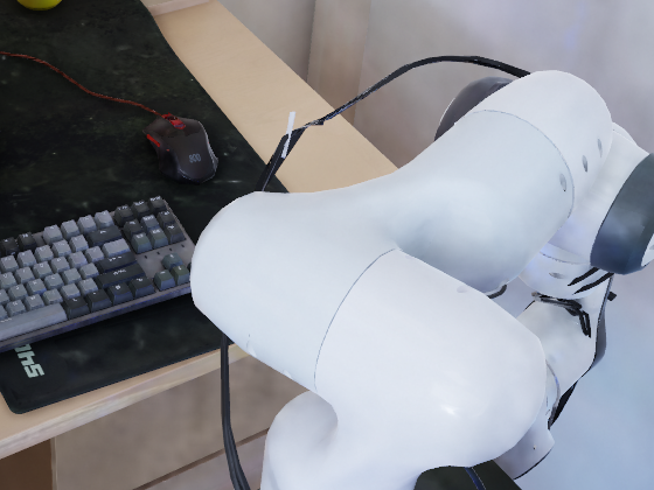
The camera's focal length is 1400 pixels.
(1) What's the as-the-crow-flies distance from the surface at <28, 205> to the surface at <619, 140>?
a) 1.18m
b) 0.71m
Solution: b
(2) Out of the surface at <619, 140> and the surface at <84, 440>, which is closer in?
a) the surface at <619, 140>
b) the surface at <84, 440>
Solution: a
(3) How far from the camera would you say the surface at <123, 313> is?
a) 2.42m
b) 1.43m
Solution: b
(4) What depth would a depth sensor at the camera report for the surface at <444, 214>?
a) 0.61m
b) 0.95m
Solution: b
